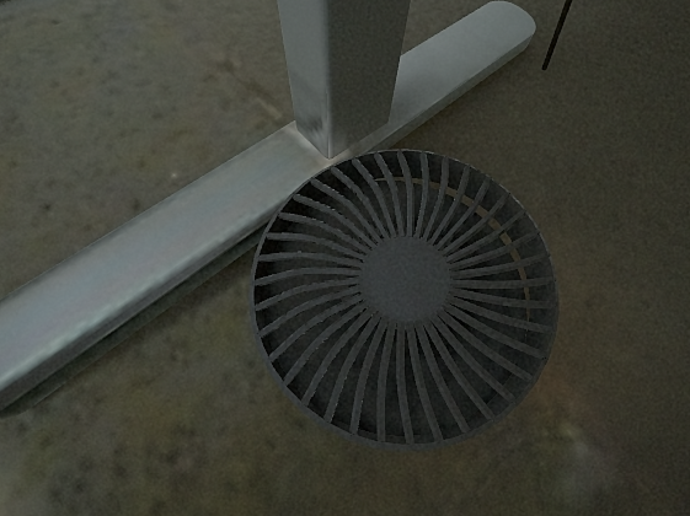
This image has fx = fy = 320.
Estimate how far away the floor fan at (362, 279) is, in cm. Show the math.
Real size: about 20.3 cm
Edges: (264, 230), (543, 369)
Apparent size = sqrt((543 - 264)^2 + (369 - 230)^2) = 312 px
Distance = focal length * real size / apparent size = 320 * 20.3 / 312 = 20.8 cm
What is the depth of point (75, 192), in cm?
29.3
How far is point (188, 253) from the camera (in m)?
0.25
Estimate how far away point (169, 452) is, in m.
0.23
